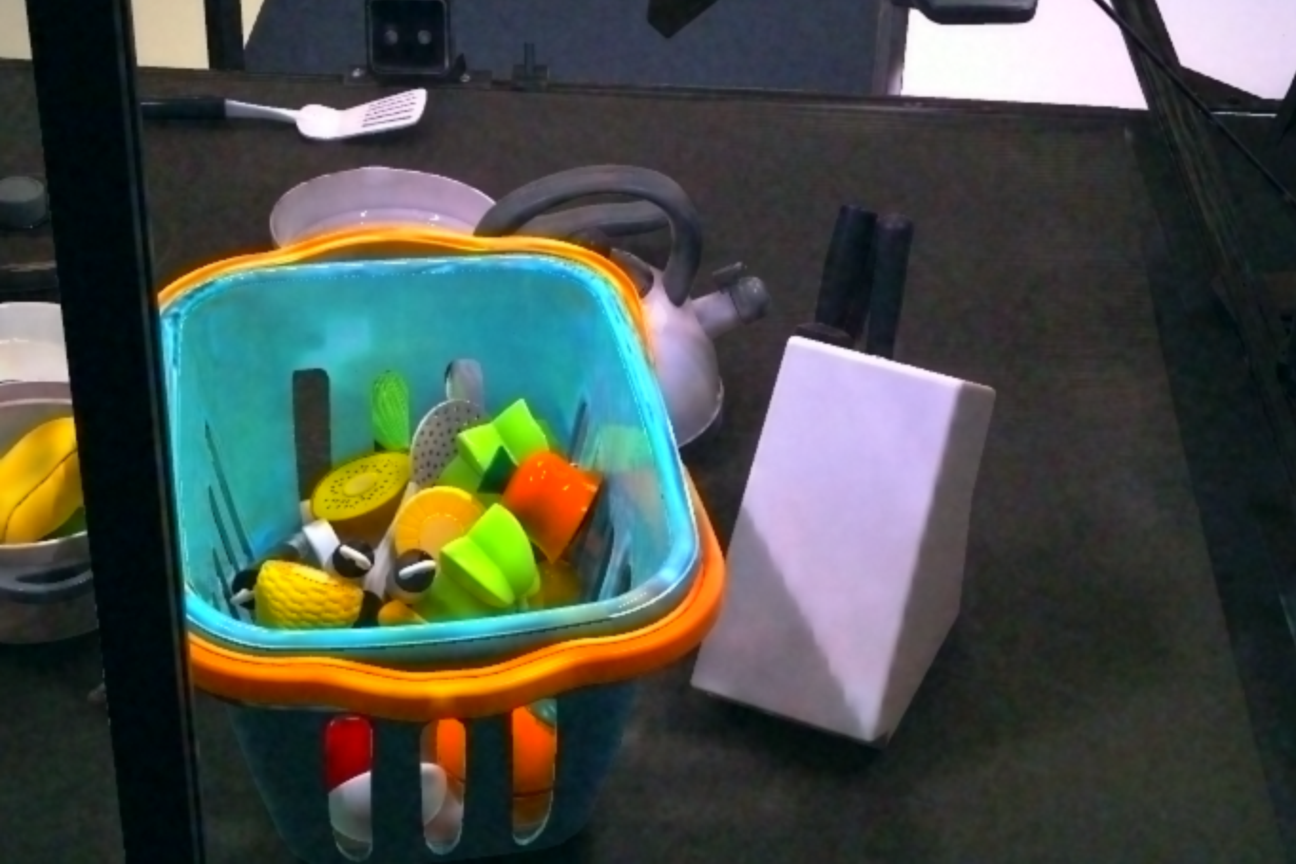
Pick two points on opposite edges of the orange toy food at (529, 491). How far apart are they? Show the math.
Physical size ≈ 4.2 cm
Opposite edges: (488, 468), (585, 522)
Apparent size = sqrt((585 - 488)^2 + (522 - 468)^2) = 111 px
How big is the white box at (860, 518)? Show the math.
Physical size ≈ 14.0 cm
Opposite edges: (802, 725), (905, 364)
Apparent size = sqrt((905 - 802)^2 + (725 - 364)^2) = 375 px
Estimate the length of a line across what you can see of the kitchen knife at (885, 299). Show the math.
Physical size ≈ 5.4 cm
Opposite edges: (878, 356), (898, 214)
Apparent size = sqrt((898 - 878)^2 + (356 - 214)^2) = 143 px
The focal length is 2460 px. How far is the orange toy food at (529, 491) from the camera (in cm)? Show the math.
Depth = focal length * physical size / apparent size = 2460 * 4.2 / 111 = 93.1 cm
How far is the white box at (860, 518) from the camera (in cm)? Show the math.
Depth = focal length * physical size / apparent size = 2460 * 14.0 / 375 = 91.8 cm
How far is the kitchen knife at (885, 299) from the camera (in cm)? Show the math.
Depth = focal length * physical size / apparent size = 2460 * 5.4 / 143 = 92.9 cm
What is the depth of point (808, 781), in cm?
92.3
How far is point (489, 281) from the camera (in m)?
0.978
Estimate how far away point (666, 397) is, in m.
1.066
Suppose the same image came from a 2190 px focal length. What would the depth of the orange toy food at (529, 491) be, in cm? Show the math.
Depth = focal length * physical size / apparent size = 2190 * 4.2 / 111 = 82.9 cm
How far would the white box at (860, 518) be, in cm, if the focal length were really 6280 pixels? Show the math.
Depth = focal length * physical size / apparent size = 6280 * 14.0 / 375 = 234.5 cm
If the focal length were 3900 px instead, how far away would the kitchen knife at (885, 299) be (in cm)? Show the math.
Depth = focal length * physical size / apparent size = 3900 * 5.4 / 143 = 147.3 cm
